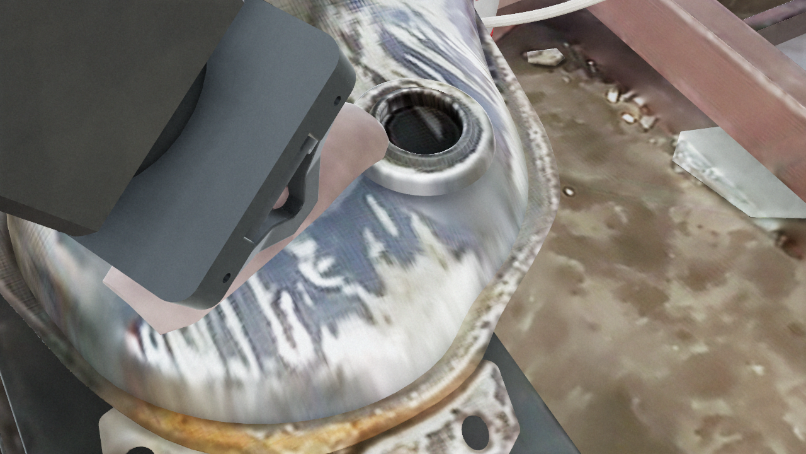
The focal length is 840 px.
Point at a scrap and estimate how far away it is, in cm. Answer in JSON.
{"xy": [544, 55], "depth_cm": 85.5}
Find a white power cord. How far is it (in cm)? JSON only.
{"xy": [497, 21], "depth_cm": 57.8}
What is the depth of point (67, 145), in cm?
13.8
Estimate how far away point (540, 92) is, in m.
0.832
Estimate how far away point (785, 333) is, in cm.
67.9
